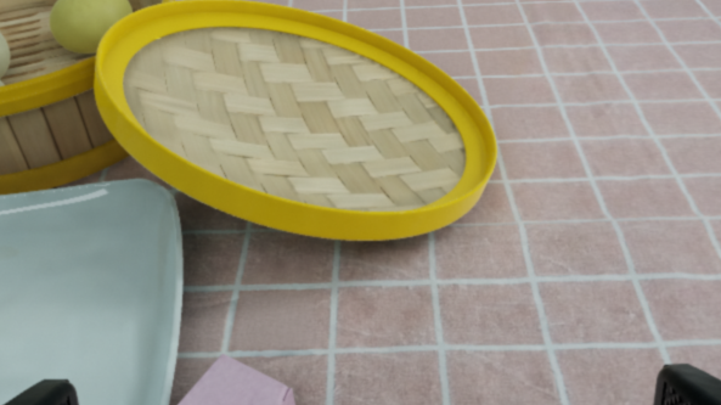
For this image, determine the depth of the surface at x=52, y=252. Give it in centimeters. 34.4 centimeters
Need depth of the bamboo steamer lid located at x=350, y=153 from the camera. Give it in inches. 15.2 inches
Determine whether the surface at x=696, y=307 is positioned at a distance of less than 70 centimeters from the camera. yes
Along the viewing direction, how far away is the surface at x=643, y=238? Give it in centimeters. 34.9 centimeters
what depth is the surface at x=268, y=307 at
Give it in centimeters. 32.2 centimeters
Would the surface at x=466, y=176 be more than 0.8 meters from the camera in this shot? no
